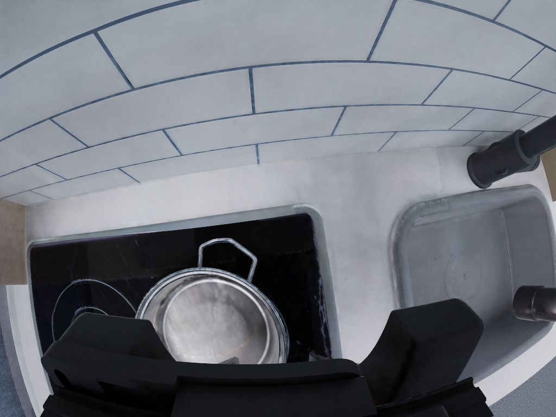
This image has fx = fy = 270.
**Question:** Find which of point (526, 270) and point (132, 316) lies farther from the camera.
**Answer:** point (526, 270)

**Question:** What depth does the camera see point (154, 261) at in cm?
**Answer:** 18.4 centimeters

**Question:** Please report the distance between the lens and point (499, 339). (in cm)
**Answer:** 20.7 centimeters

